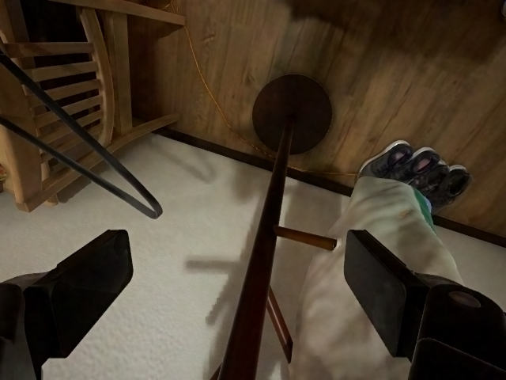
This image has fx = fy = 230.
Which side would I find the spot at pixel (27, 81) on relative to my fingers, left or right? left
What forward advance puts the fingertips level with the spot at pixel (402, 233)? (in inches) 5.5
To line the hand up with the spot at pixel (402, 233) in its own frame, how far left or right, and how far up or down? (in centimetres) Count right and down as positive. (17.1, 5.8)
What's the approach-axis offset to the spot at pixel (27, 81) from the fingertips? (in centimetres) 26.1
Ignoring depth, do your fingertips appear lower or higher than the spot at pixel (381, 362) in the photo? higher
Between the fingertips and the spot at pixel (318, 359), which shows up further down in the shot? the spot at pixel (318, 359)
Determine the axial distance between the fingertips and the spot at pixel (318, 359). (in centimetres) 10.5
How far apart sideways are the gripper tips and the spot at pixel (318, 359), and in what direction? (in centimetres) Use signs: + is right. 7.7
